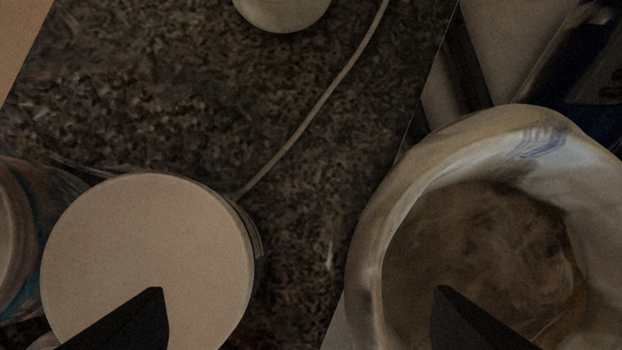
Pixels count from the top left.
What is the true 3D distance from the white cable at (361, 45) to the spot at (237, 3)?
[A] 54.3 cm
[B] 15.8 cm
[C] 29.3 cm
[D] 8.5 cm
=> [D] 8.5 cm
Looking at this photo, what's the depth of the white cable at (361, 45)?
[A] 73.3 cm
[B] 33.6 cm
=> [B] 33.6 cm
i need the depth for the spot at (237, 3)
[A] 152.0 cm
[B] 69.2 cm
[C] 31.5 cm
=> [C] 31.5 cm
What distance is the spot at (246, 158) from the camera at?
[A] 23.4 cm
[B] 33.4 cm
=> [B] 33.4 cm
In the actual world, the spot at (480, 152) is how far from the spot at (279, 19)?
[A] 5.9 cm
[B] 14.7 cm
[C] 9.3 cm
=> [B] 14.7 cm
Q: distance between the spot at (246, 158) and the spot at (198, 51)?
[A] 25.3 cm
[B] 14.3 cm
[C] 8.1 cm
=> [C] 8.1 cm
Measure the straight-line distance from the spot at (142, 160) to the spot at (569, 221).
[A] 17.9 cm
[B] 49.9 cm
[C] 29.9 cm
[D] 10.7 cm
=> [C] 29.9 cm
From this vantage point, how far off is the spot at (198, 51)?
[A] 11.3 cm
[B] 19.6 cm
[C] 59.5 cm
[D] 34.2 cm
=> [D] 34.2 cm
